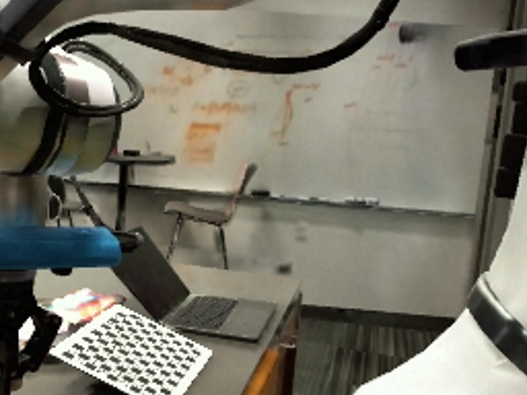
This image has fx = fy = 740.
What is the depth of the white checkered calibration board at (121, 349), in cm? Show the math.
Real span ≈ 20.9 cm
Edges: (80, 329), (191, 384)
Span in pixels = sqrt((191 - 80)^2 + (384 - 329)^2) = 124 px
Distance = focal length * real span / span in pixels = 740 * 20.9 / 124 = 124.7 cm
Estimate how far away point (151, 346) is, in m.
1.31
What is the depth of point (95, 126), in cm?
57.1
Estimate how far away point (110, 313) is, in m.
1.37
